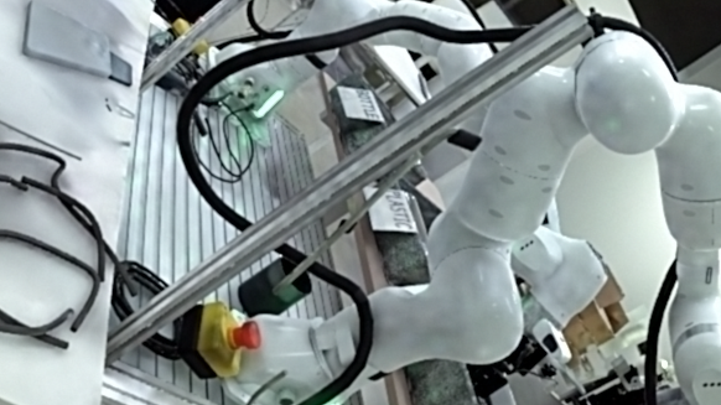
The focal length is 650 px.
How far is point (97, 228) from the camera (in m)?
0.68
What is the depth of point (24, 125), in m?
0.69
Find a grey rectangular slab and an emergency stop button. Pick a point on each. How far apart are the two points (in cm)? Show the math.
Grey rectangular slab: pixel (68, 42), depth ≈ 82.7 cm
Emergency stop button: pixel (212, 356), depth ≈ 82.9 cm
Difference in the image plane ≈ 47.9 cm
Depth difference = 82.9 − 82.7 = 0.2 cm
Total distance = √(difference in the image plane² + depth difference²) = √(47.9² + 0.2²) = 47.9 cm
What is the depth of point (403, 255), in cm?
123.7
